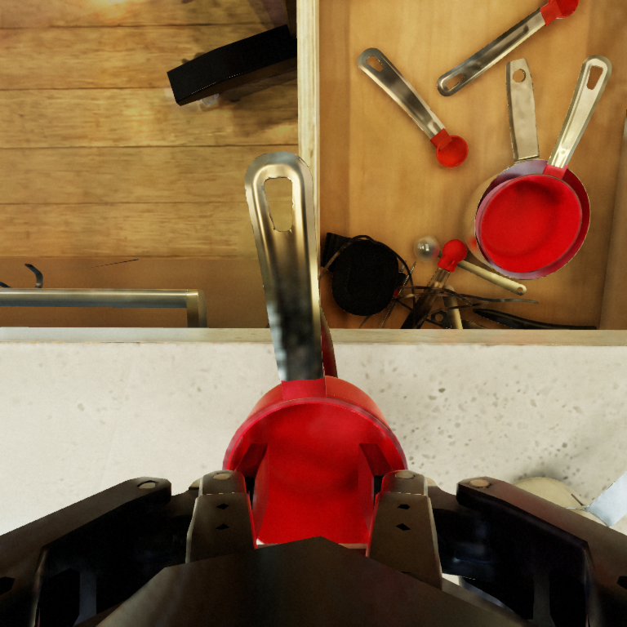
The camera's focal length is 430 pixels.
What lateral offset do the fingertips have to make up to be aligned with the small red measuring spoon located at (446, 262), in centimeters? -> right by 11.2
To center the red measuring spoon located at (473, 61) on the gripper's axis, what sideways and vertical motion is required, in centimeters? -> right by 12.3, then up by 25.3
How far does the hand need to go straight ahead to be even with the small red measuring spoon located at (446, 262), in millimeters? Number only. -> 201
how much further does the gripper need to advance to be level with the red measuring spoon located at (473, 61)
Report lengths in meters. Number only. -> 0.167
